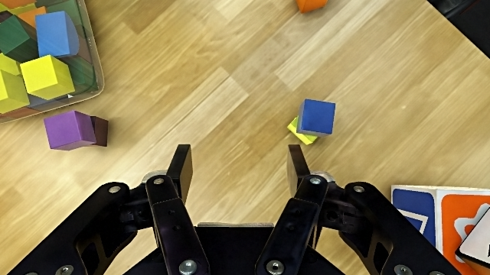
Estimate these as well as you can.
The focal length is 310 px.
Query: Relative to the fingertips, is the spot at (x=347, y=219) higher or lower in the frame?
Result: lower
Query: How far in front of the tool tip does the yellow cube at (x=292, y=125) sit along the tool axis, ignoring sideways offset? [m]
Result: 0.080 meters
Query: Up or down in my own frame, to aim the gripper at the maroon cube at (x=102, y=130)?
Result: down
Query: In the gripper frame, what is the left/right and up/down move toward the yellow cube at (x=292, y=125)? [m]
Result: right by 0.045 meters; down by 0.015 meters
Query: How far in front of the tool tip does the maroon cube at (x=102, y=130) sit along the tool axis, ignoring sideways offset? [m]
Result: 0.090 meters
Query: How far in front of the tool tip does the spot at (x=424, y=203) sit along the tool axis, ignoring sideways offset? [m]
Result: 0.021 meters
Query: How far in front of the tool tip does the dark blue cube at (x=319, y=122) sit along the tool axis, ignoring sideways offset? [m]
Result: 0.057 meters
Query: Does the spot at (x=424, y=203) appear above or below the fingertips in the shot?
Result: below
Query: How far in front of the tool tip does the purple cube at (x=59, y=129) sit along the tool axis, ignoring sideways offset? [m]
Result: 0.054 meters
